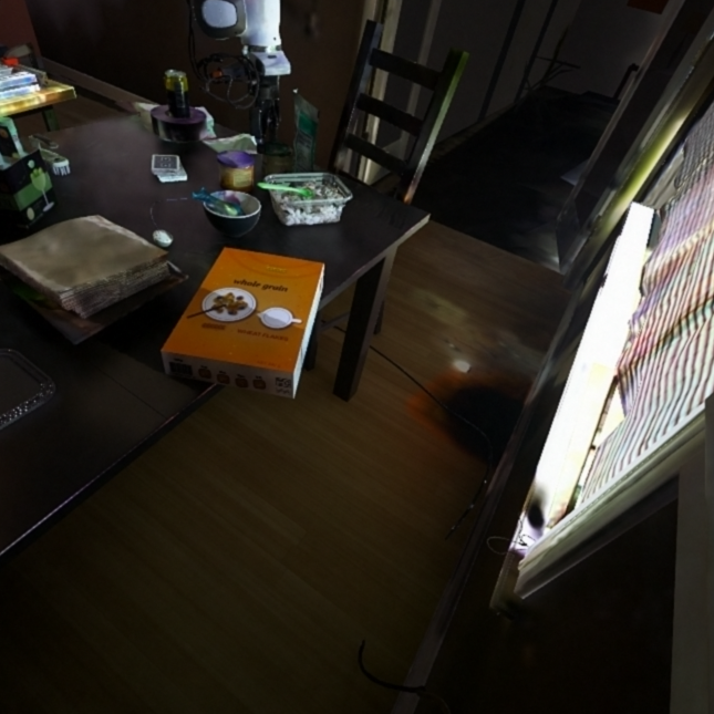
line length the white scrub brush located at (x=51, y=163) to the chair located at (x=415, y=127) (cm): 103.8
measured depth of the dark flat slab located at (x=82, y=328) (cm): 58.8
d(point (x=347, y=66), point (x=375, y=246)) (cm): 206.6
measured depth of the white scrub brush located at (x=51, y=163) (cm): 93.2
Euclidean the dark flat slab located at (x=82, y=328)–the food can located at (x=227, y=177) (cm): 58.4
